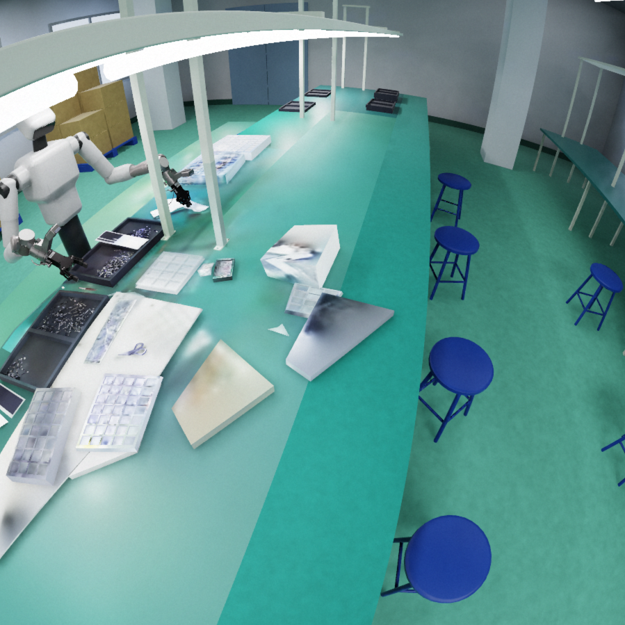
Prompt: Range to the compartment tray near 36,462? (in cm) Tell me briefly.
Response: 73 centimetres.

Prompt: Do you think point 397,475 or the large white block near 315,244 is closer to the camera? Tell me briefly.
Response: Point 397,475, I think.

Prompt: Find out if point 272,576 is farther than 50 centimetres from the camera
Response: Yes.

